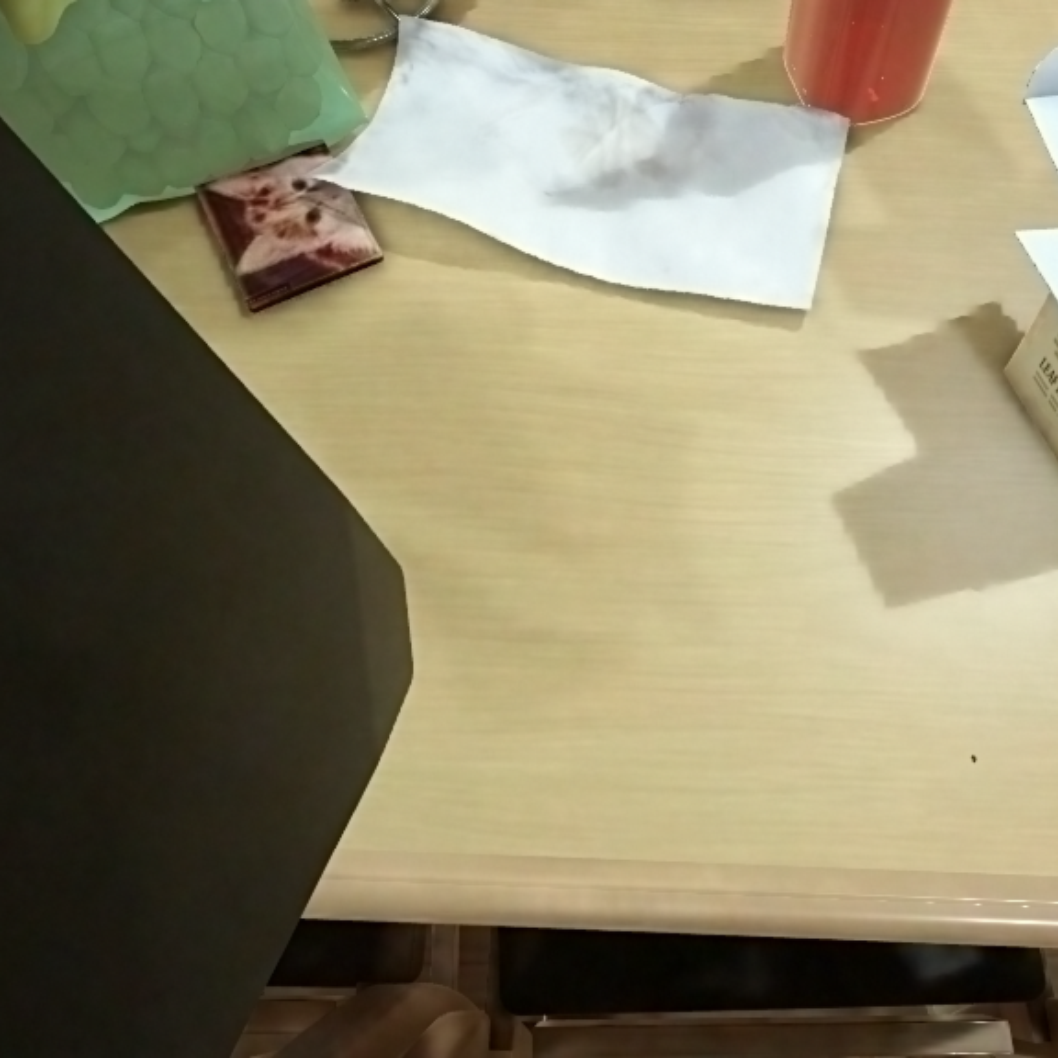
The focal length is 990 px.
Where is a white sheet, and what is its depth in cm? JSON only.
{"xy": [493, 118], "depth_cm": 56.9}
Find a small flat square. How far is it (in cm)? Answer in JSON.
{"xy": [294, 215], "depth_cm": 53.2}
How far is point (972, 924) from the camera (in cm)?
40.3
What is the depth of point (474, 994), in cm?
108.4
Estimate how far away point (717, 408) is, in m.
0.49
